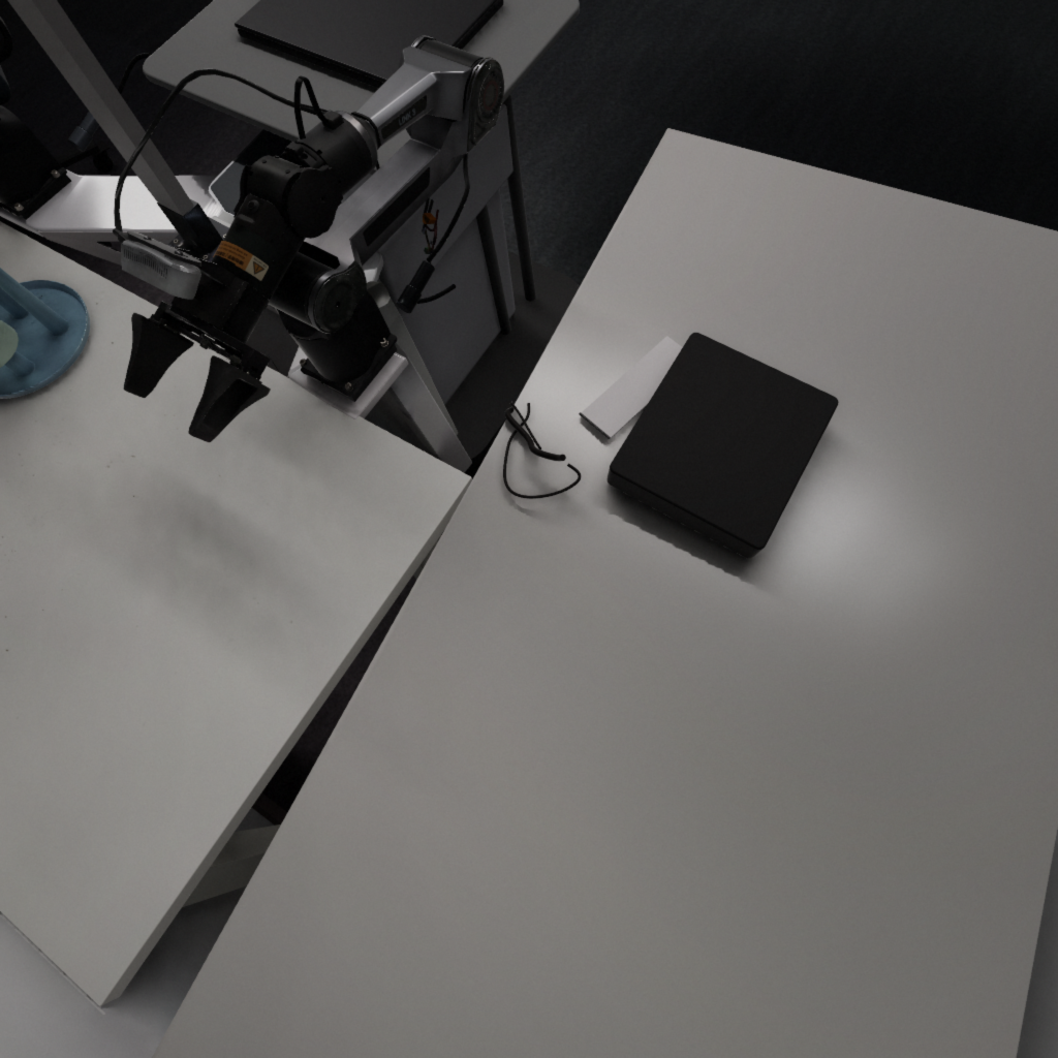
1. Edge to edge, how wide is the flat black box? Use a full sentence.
Edge to edge, the flat black box spans 17.6 cm.
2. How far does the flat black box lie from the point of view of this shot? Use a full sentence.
The flat black box sits 66.1 cm from the camera.
